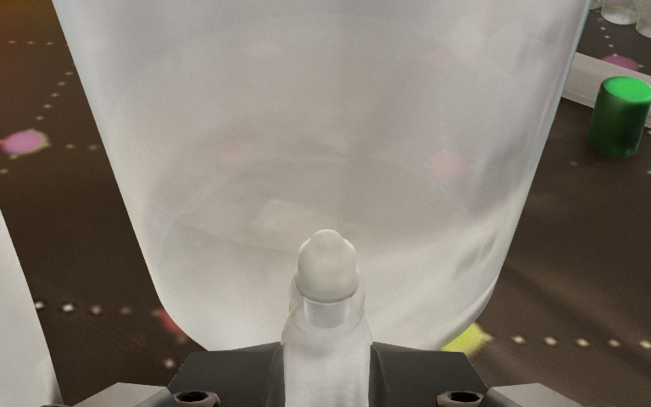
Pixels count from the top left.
**Question:** What's the depth to the green cap @ (621, 126)? Round it. Spell it out.
**Answer:** Twenty-four centimetres.

**Question:** Horizontal alignment with the green cap @ (621, 126) requires moving which way, left or right?
**Answer:** Right.

**Question:** Measure how far the green cap @ (621, 126) sits above or below the gripper's centerline in the wrist view. Round it. Spell it out.
**Answer:** Up: five centimetres.

